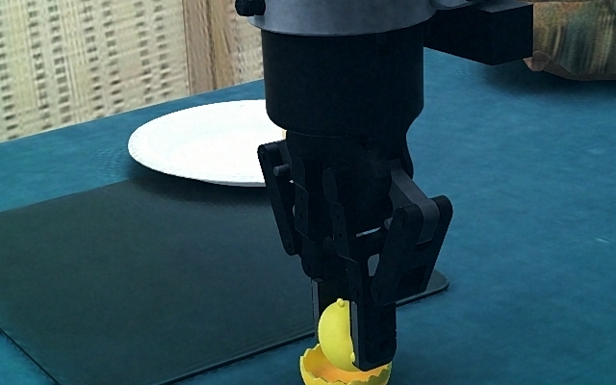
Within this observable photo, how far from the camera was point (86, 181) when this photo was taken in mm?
981

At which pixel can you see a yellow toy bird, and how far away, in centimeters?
(330, 320), 64.0 centimeters

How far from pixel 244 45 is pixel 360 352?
3.125 ft

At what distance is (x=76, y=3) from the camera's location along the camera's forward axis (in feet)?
4.63

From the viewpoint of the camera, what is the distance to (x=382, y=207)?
23.73 inches

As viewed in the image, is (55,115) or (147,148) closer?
(147,148)

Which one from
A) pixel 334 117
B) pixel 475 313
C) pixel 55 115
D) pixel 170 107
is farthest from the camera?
pixel 55 115

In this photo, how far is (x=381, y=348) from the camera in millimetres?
633

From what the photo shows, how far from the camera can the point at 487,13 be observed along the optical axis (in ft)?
1.94

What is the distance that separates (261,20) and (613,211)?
0.39m

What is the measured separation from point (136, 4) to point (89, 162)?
467 mm

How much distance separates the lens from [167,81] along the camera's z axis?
4.920 ft

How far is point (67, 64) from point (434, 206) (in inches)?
36.27

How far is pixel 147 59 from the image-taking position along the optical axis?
58.16 inches

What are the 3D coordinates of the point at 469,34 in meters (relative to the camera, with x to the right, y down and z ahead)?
(0.076, -0.074, 0.605)

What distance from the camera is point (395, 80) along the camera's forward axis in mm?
577

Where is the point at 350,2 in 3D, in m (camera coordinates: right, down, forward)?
(0.018, -0.081, 0.551)

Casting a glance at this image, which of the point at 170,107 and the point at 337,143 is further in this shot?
the point at 170,107
